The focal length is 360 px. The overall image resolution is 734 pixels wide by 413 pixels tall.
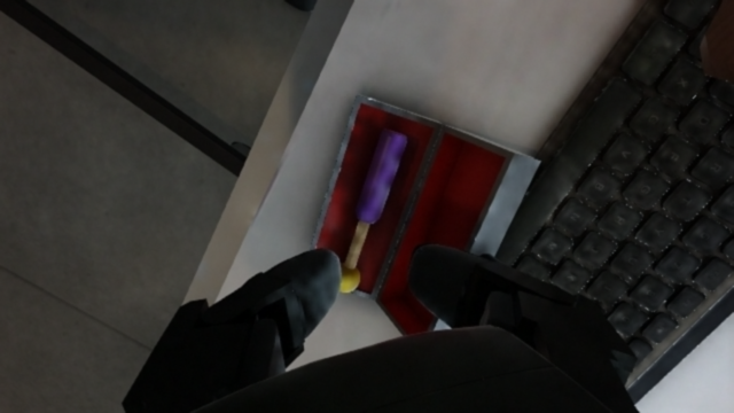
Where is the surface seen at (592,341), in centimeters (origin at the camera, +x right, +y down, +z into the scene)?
(4.6, 2.7, 7.4)

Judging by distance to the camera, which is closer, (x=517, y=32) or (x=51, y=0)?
(x=517, y=32)

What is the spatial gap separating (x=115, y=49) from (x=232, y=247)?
3.175 feet

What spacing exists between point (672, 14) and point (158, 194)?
3.711 feet

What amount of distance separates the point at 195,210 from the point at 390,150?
997mm

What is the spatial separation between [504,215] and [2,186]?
4.748 feet

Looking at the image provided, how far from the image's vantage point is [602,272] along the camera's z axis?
0.195m

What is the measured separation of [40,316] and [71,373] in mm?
231

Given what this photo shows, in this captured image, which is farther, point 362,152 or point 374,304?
point 374,304

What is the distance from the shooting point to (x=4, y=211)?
1.092m

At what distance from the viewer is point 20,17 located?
2.594ft

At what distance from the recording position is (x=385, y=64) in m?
0.188

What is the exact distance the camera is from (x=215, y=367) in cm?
7.8

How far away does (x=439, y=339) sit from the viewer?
0.056 meters

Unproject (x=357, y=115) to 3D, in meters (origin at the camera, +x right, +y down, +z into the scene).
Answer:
(-0.005, -0.045, 0.181)

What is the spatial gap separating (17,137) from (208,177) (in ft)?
1.801

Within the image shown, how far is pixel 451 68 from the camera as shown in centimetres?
18.6

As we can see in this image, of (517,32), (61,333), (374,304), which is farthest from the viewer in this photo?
(61,333)

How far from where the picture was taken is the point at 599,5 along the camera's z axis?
172 millimetres

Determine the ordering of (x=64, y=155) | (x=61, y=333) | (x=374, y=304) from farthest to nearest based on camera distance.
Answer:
(x=61, y=333) > (x=64, y=155) > (x=374, y=304)

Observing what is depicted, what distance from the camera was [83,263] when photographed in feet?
3.679

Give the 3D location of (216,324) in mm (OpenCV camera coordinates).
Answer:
(-39, 30, 93)

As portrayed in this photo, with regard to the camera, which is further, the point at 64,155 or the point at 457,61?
the point at 64,155
